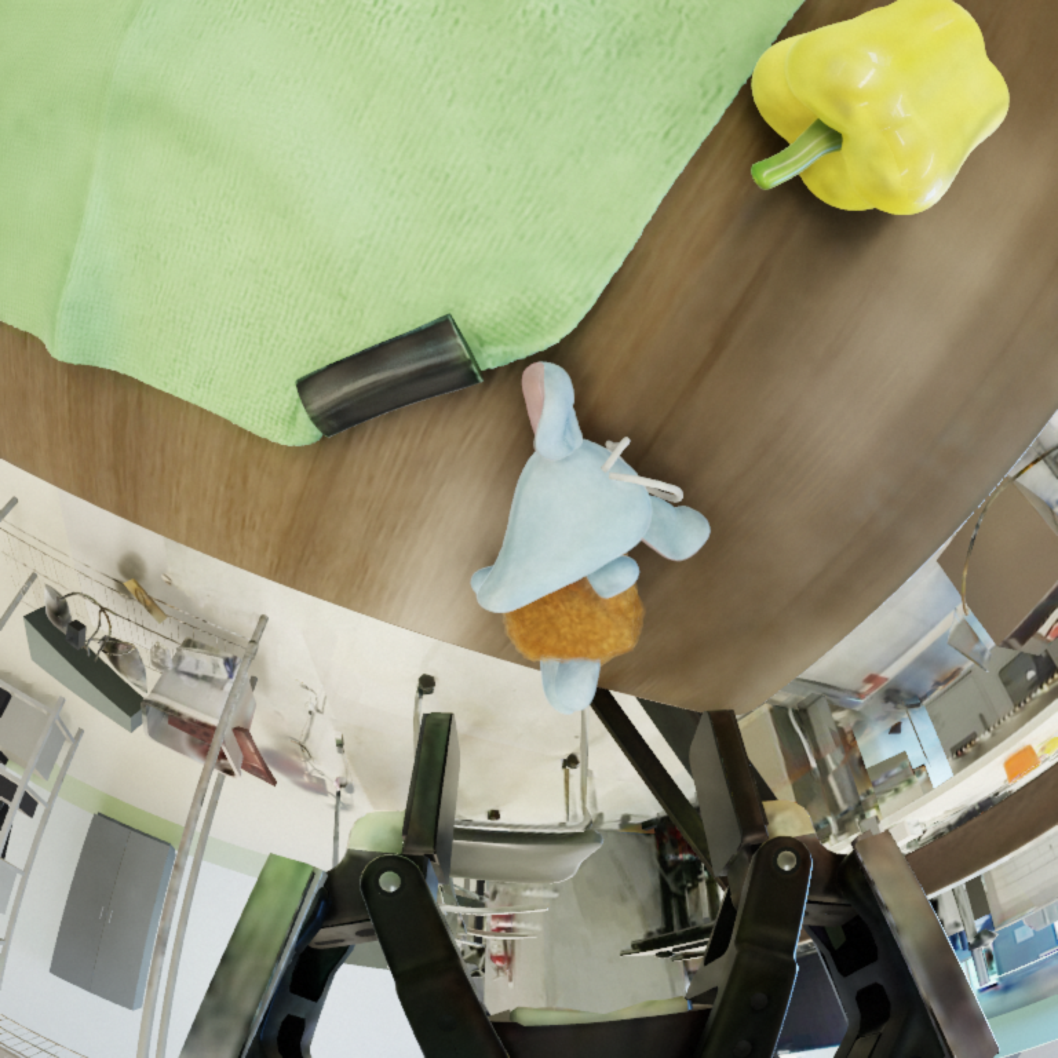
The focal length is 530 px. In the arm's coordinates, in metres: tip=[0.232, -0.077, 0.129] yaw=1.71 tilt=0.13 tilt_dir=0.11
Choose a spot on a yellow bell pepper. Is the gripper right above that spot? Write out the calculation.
Yellow bell pepper: at (887, 143)
Spot straight below the gripper: (570, 627)
Offset right in the picture ≈ 0.054 m
Offset up in the picture ≈ 0.134 m
Picture right, in the arm's axes = (cos(yaw), sin(yaw)) = (cos(1.71), sin(1.71)) = (-0.139, 0.990)
Picture up, in the arm's axes = (-sin(yaw), cos(yaw)) = (-0.990, -0.139)
Move = offset right × picture right + offset up × picture up = 0.054 × (-0.139, 0.990) + 0.134 × (-0.990, -0.139) = (-0.140, 0.035) m
New position = tip + move = (0.232, -0.077) + (-0.140, 0.035) = (0.092, -0.042) m
Distance to move = √((-0.140)² + 0.035²) = 0.144 m
Lined up (within 0.02 m)? 0.144 ≥ 0.02, so no
